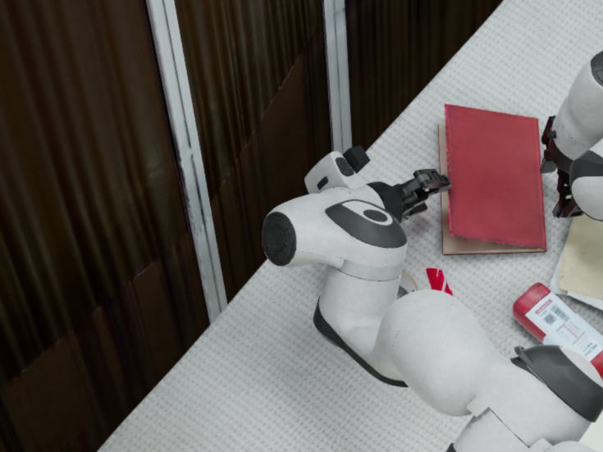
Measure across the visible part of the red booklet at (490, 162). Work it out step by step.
True size ~ 21.2 cm
Opposite edges: (489, 110), (494, 253)
Apparent size = sqrt((494 - 489)**2 + (253 - 110)**2) = 143 px
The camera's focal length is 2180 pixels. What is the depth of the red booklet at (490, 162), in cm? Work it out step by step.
Depth = focal length * true size / apparent size = 2180 * 21.2 / 143 = 323.2 cm
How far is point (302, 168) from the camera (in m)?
3.570
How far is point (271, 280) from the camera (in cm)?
301.5
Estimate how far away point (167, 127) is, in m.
2.848
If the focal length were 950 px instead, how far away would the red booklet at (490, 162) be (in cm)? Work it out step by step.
Depth = focal length * true size / apparent size = 950 * 21.2 / 143 = 140.8 cm
